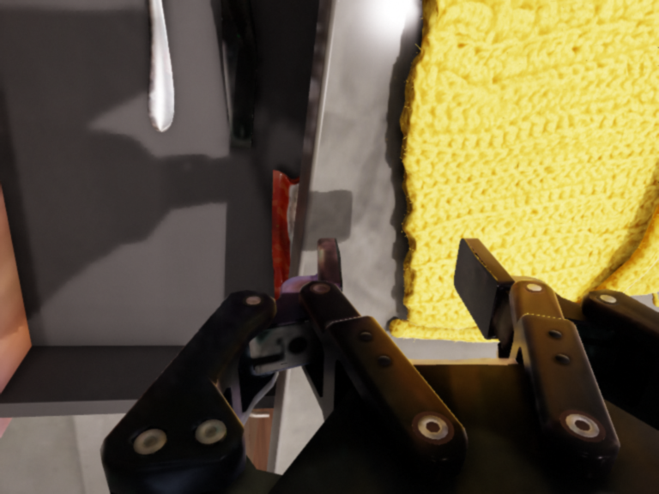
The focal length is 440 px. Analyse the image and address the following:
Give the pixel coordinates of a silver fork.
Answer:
(161, 112)

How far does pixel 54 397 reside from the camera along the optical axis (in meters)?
0.347

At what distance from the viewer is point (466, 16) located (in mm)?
194

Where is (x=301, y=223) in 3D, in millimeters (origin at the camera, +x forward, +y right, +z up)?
(256, -16, 14)

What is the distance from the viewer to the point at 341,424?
8.4cm

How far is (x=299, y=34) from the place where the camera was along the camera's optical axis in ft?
1.051

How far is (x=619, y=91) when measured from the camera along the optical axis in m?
0.225

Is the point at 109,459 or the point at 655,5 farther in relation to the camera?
the point at 655,5

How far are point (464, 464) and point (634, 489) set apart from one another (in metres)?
0.027

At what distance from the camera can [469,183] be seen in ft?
0.766

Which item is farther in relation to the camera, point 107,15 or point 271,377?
point 107,15

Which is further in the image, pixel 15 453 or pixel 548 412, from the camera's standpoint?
pixel 15 453

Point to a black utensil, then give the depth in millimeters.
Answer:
(238, 70), 316 millimeters

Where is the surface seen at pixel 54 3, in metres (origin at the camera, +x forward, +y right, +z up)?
(0.287, -0.179, 0.159)

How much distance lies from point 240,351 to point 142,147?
0.922ft

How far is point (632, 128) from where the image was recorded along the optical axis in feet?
0.773

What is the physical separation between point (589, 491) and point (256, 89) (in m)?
0.320

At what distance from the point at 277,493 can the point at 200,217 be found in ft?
1.053

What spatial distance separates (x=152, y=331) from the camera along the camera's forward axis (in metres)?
0.410
